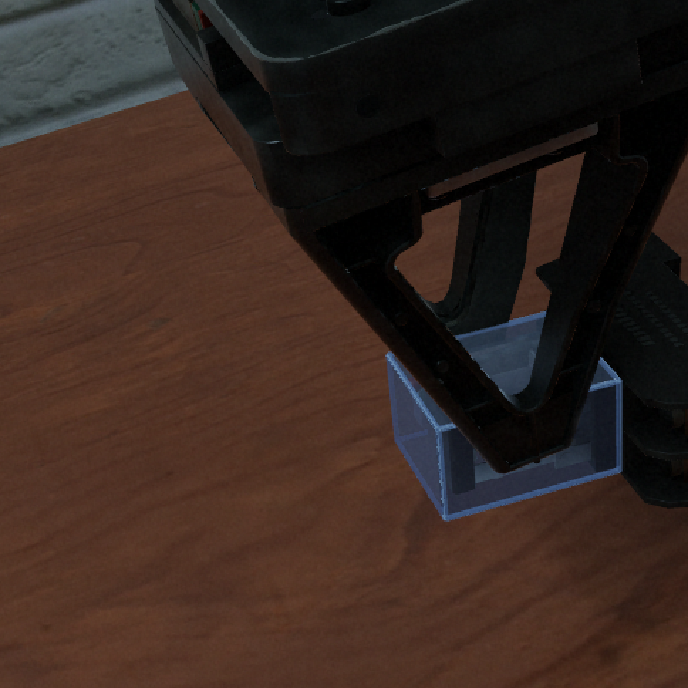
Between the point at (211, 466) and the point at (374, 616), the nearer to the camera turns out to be the point at (374, 616).
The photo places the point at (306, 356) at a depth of 421 millimetres.
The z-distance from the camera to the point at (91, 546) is 363 millimetres.
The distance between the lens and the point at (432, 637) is 324 millimetres.
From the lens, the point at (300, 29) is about 190 millimetres away.
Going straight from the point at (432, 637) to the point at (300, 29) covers 170 millimetres.
